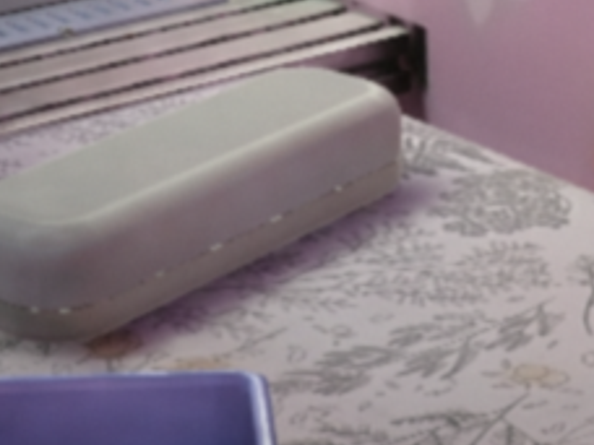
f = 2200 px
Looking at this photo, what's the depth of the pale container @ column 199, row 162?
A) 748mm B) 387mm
A
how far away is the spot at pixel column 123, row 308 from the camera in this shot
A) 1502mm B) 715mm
B
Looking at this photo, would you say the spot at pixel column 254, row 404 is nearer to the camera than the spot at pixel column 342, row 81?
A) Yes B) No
A
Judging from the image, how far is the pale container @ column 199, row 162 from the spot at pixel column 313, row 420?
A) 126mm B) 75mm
A
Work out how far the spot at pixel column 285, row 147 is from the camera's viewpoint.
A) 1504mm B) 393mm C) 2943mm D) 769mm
D
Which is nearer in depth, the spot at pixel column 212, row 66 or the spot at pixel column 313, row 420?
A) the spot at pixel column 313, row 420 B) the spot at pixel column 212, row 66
A
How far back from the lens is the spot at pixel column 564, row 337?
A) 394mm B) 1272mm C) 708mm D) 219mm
C
